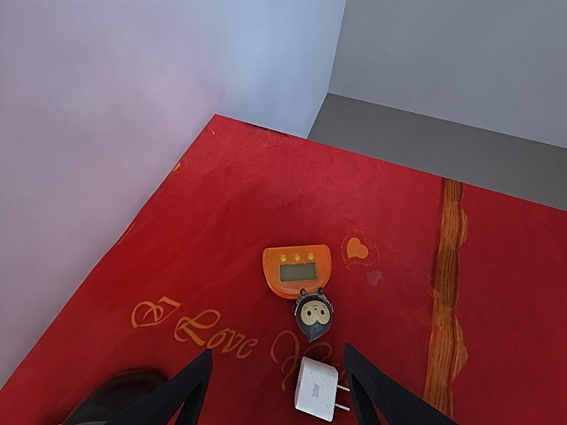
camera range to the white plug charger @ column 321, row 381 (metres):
0.165
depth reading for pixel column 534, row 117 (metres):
1.187
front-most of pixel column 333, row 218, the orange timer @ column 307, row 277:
orange timer @ column 307, row 277
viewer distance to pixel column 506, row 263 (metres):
0.227
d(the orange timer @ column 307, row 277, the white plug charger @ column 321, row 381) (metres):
0.085
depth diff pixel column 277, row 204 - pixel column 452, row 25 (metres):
-0.730
